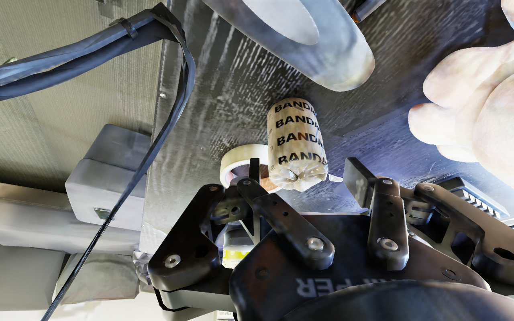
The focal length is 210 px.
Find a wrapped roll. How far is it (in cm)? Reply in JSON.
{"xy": [289, 132], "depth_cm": 17.4}
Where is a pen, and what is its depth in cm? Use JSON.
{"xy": [360, 14], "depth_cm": 14.0}
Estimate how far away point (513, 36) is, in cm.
15.9
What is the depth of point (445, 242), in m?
0.100
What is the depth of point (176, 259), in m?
0.073
